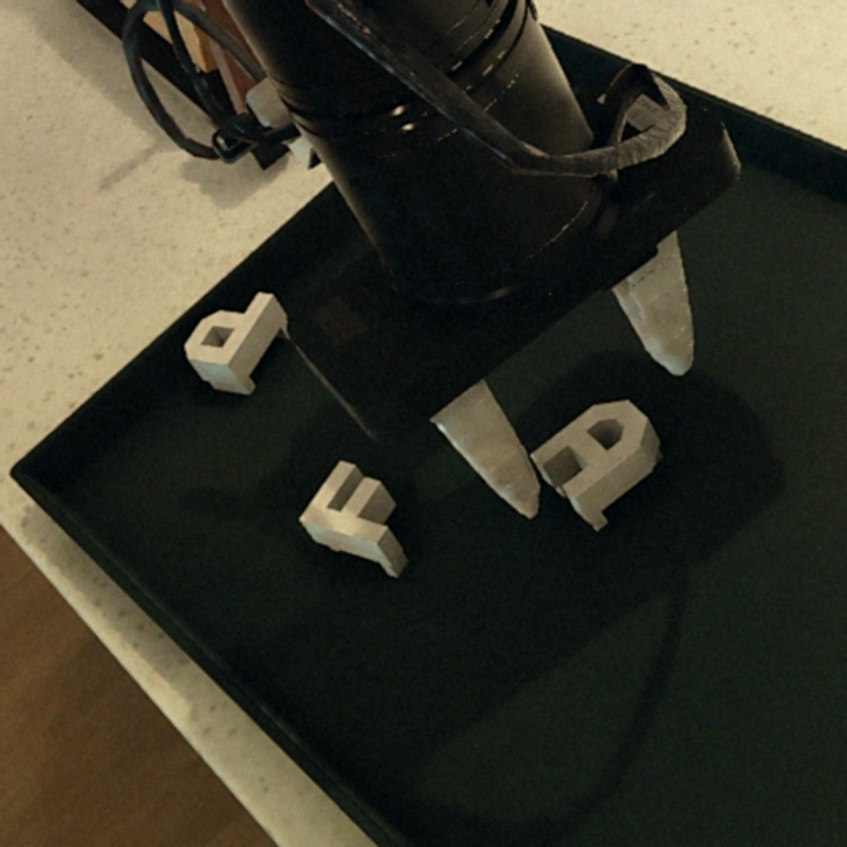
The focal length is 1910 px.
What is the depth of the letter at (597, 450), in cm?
53.7
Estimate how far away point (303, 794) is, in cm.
51.4
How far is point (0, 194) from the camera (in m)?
0.77
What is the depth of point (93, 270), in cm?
71.1
